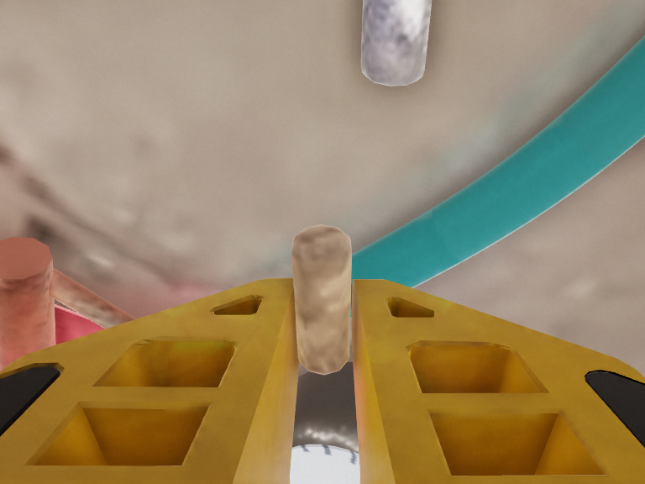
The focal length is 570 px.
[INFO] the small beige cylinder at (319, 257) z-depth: 70 millimetres
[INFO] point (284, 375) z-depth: 69 millimetres
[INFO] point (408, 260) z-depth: 143 millimetres
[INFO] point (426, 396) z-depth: 50 millimetres
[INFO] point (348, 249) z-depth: 72 millimetres
